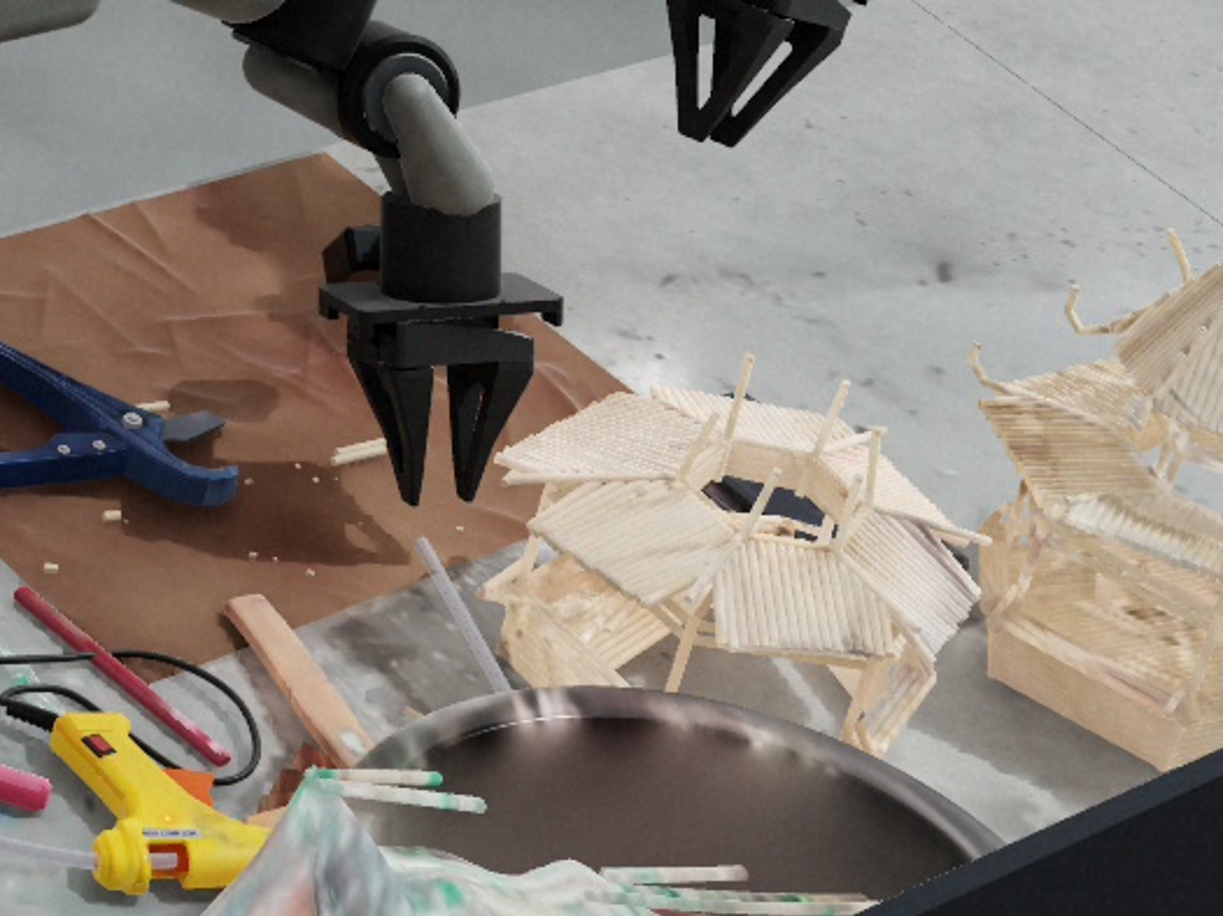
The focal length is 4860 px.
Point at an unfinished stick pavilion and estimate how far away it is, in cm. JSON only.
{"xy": [646, 565], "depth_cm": 216.3}
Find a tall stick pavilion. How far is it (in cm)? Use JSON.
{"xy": [1130, 660], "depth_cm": 236.3}
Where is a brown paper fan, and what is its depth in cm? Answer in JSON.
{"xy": [294, 663], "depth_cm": 219.9}
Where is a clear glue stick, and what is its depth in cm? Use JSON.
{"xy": [478, 649], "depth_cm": 226.1}
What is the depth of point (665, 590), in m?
2.145
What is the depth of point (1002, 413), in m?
2.343
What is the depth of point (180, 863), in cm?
205.5
